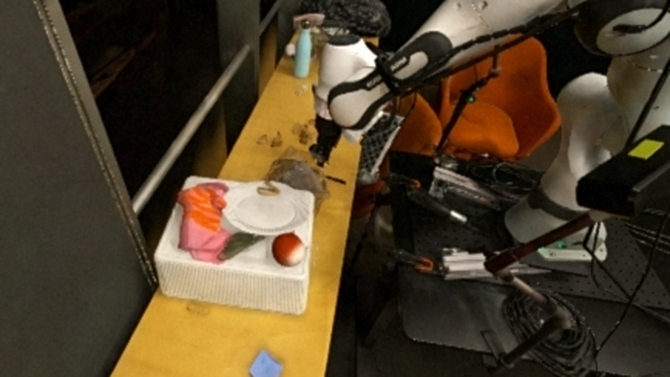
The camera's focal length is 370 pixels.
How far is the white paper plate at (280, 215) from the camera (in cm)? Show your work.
True span ≈ 21.4 cm
Opposite edges: (225, 207), (310, 207)
Span in pixels = 310 - 225 = 85 px
Depth = focal length · true span / span in pixels = 370 · 21.4 / 85 = 93.2 cm
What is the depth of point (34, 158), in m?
0.53
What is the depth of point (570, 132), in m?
0.75
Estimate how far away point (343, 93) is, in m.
0.69
